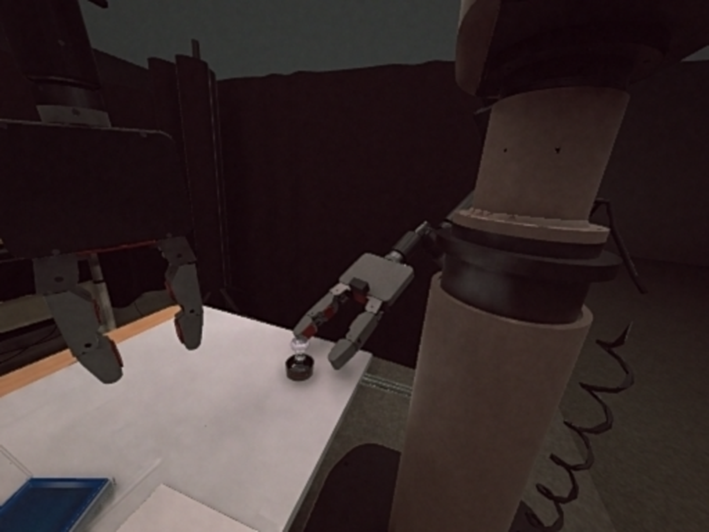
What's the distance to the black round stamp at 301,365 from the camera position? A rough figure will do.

48 cm

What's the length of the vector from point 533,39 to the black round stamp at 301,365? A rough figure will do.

51 cm

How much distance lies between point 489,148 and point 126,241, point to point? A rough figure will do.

38 cm

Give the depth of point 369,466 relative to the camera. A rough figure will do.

68 cm

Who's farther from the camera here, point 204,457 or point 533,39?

point 204,457

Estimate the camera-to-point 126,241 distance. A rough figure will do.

28 cm

